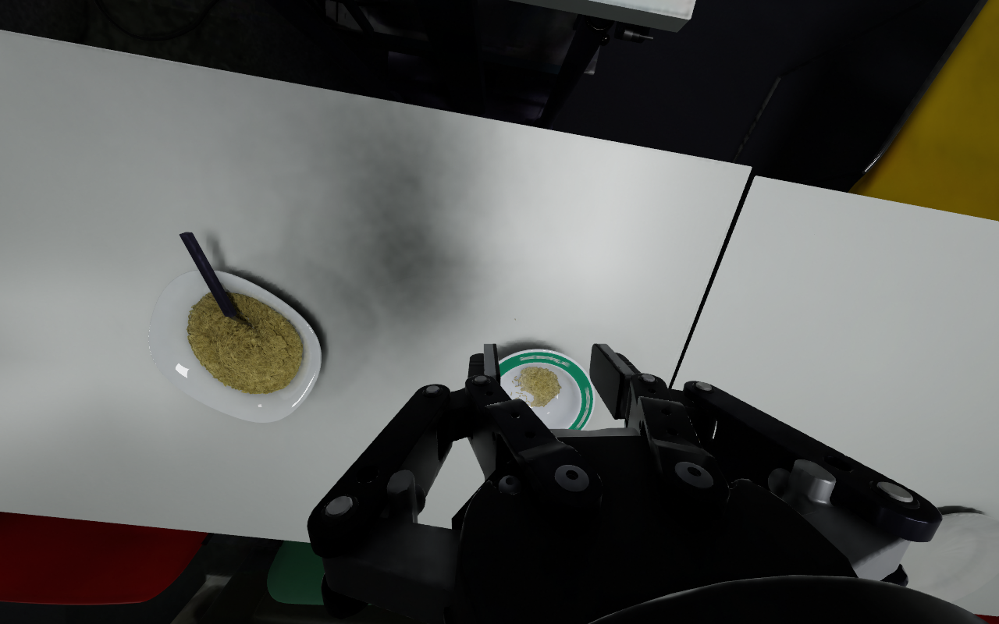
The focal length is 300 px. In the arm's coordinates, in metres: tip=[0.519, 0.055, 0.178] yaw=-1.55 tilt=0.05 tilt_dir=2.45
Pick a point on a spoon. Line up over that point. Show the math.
Spoon: pixel (224, 307)
Spot straight below the gripper: (515, 270)
Error right in the picture ~ -0.376 m
Error up in the picture ~ -0.046 m
Picture right, in the arm's axes = (cos(yaw), sin(yaw)) = (cos(-1.55), sin(-1.55)) = (0.021, -1.000)
Picture up, in the arm's axes = (-sin(yaw), cos(yaw)) = (1.000, 0.021)
Move = error right * picture right + error up * picture up = -0.376 * (0.021, -1.000) + (-0.046) * (1.000, 0.021) = (-0.054, 0.375) m
Target = tip + move = (0.519, 0.055) + (-0.054, 0.375) = (0.465, 0.430) m
Length of the move = sqrt((-0.054)**2 + 0.375**2) = 0.379 m
Lined up before the move (within 0.02 m)? 0.379 >= 0.02, so no
